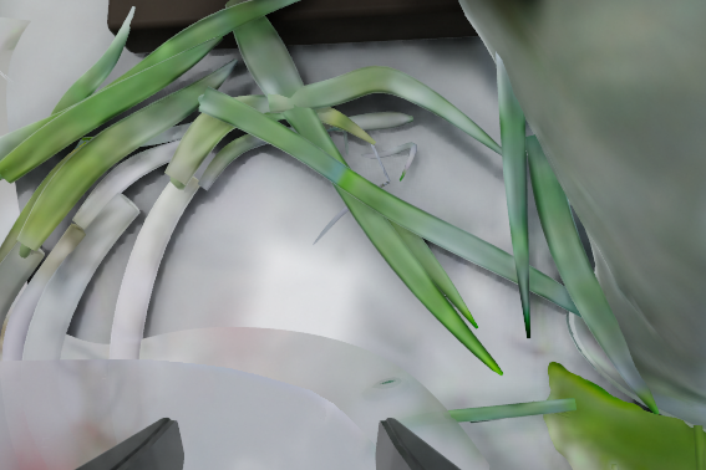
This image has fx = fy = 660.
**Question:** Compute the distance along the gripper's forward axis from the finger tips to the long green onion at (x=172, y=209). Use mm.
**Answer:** 141 millimetres

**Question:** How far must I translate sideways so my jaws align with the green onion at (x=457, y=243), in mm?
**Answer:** right by 59 millimetres

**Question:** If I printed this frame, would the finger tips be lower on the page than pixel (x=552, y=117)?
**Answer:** yep

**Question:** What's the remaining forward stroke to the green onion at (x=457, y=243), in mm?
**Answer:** 113 millimetres

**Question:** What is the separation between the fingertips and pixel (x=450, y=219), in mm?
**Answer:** 153 millimetres

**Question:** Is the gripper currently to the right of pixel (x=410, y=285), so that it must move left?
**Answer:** nope

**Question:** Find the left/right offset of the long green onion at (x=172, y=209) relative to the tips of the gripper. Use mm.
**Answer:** left by 47 millimetres

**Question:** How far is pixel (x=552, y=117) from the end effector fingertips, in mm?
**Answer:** 116 millimetres

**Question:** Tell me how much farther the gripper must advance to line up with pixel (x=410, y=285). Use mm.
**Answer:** 112 millimetres

